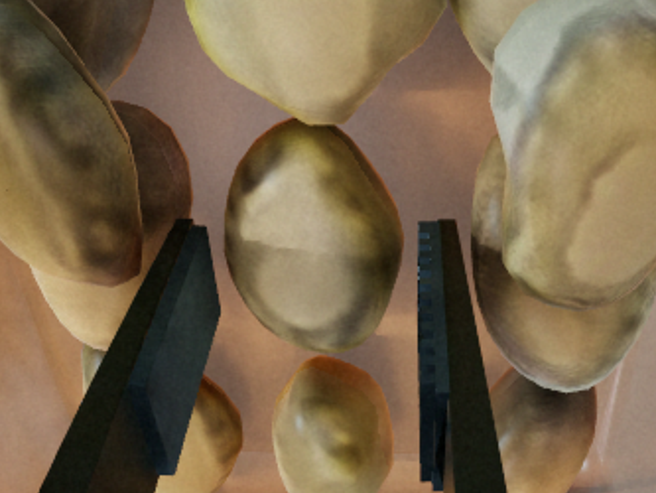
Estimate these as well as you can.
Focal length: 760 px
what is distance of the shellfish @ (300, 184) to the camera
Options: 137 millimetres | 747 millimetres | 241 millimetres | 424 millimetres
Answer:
137 millimetres
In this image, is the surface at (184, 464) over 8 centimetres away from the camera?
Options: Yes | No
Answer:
Yes
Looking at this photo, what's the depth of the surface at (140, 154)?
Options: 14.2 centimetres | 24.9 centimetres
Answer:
14.2 centimetres
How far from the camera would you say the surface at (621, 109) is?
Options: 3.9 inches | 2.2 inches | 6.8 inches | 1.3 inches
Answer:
3.9 inches
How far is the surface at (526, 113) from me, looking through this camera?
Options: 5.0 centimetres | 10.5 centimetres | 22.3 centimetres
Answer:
10.5 centimetres
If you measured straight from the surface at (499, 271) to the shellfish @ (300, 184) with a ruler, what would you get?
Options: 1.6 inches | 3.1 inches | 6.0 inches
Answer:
1.6 inches
